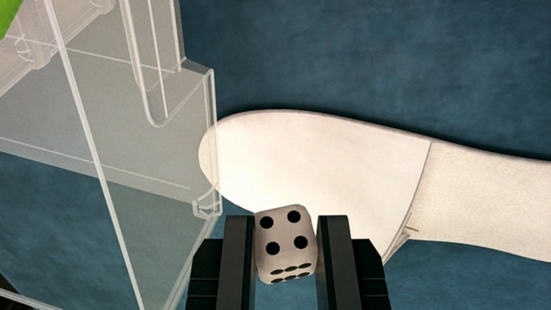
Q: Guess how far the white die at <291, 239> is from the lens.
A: 12.0 cm
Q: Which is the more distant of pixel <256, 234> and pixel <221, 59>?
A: Pixel <221, 59>
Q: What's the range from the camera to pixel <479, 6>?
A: 23.1 cm
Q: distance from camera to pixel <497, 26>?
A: 23.4 cm
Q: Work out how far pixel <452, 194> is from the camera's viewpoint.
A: 30.5 cm
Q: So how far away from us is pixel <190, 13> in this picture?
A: 28.3 cm
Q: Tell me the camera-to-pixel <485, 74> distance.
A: 25.3 cm
